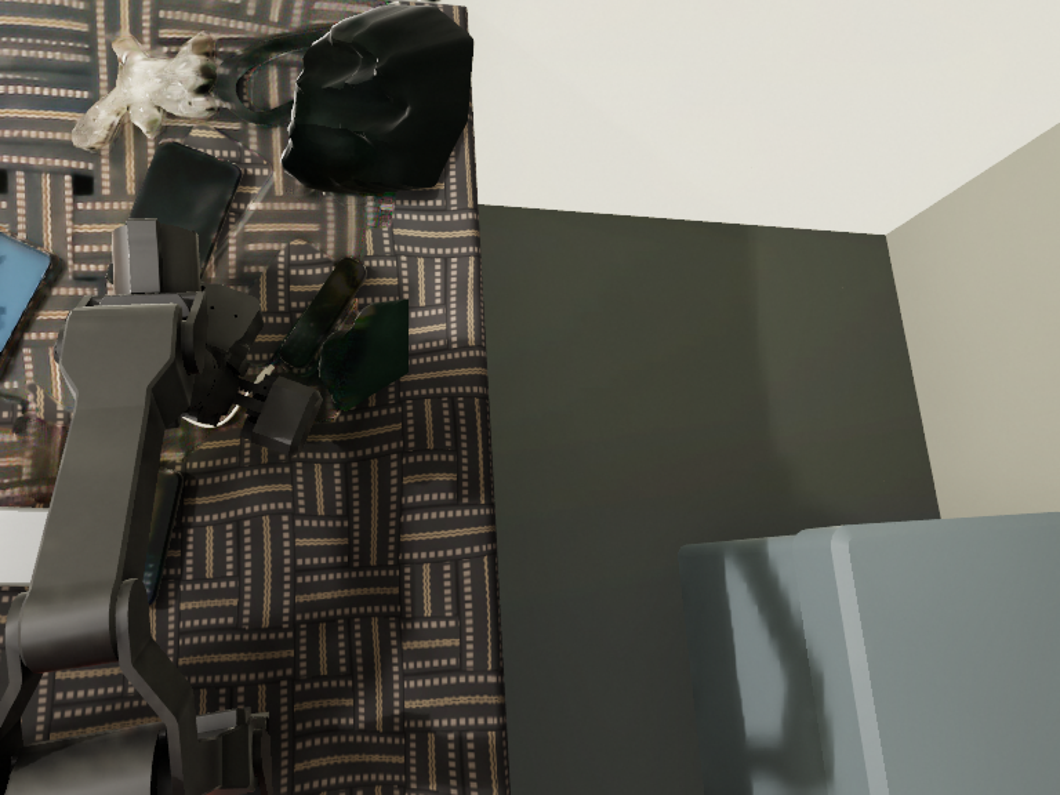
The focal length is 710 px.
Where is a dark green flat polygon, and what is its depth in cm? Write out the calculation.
Pixel: (356, 355)
Opposite edges: (321, 380), (408, 326)
Apparent span = √((408 − 321)² + (380 − 326)²) = 102 px
Actual span ≈ 10.5 cm
Distance from the camera = focal length × actual span / apparent span = 710 × 10.5 / 102 = 73.1 cm
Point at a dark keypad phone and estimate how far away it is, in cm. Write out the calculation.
Pixel: (311, 337)
Opposite edges: (289, 364), (358, 261)
Apparent span = √((358 − 289)² + (364 − 261)²) = 124 px
Actual span ≈ 13.1 cm
Distance from the camera = focal length × actual span / apparent span = 710 × 13.1 / 124 = 75.0 cm
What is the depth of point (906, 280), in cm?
146.9
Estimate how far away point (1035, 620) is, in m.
0.860
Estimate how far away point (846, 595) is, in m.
0.817
